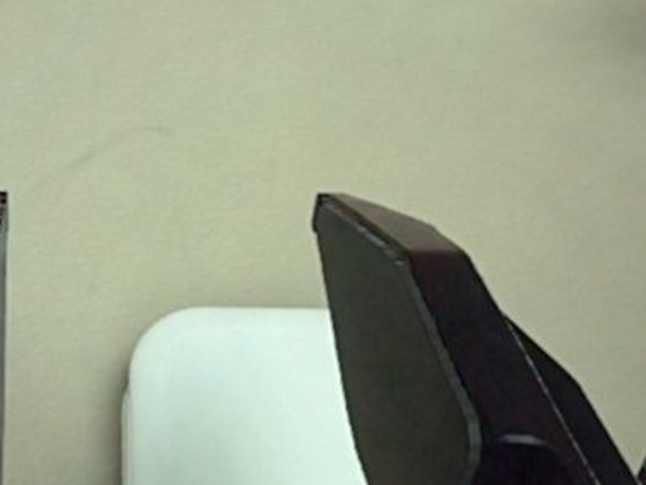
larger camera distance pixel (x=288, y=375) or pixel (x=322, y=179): pixel (x=322, y=179)
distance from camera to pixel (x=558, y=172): 31 cm
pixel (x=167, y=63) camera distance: 29 cm
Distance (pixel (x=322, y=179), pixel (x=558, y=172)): 7 cm
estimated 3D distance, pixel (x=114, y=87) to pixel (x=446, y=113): 10 cm
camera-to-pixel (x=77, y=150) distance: 27 cm
